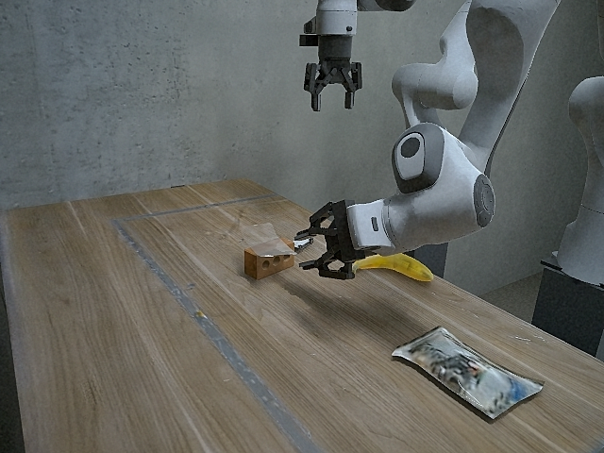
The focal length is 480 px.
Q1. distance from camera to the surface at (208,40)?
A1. 4.6 feet.

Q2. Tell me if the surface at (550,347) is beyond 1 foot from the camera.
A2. Yes.

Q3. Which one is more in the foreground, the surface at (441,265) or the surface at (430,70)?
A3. The surface at (430,70).

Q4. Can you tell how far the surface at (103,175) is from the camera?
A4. 4.5 feet.

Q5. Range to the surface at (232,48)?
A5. 4.8 feet.

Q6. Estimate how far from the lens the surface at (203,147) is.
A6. 5.0 feet.

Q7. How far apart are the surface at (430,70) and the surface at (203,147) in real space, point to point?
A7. 2.4 feet.

